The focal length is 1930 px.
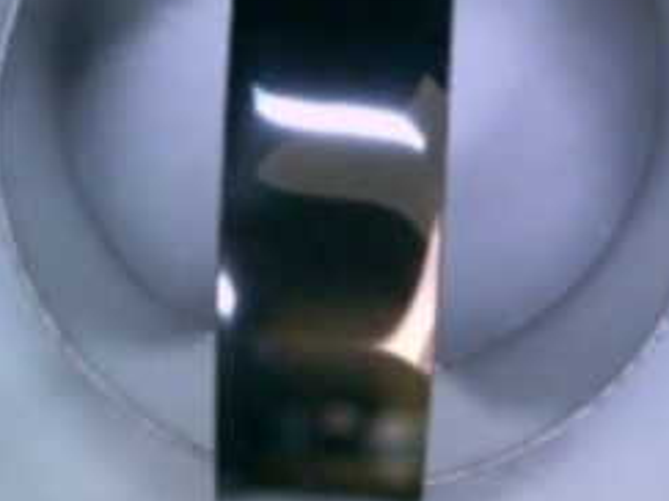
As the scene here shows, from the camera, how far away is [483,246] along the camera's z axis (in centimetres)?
20.5

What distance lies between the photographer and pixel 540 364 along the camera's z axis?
7.49 inches

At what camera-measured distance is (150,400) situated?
177mm

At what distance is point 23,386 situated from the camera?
21.0 centimetres

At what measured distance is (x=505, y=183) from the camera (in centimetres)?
20.3

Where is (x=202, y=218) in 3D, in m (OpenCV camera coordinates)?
(-0.014, -0.003, 0.205)

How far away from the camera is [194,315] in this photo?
0.681 ft

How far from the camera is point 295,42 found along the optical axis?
0.125 meters

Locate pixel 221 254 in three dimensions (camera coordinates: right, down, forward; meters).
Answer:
(-0.007, 0.000, 0.125)

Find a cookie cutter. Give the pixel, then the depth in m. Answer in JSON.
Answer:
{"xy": [309, 97], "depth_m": 0.125}

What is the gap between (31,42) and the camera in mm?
179
